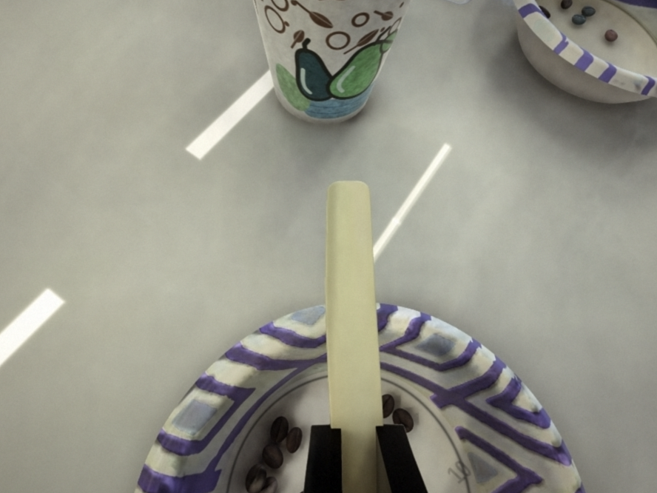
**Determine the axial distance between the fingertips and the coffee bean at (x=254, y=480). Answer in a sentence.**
In the pointing direction, the distance still to close between the jaws and the coffee bean at (x=254, y=480) is 4.5 cm.

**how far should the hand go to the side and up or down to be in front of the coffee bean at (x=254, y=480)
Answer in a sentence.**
To point right at the coffee bean at (x=254, y=480), I need to shift 3.5 cm left and 4.1 cm down.

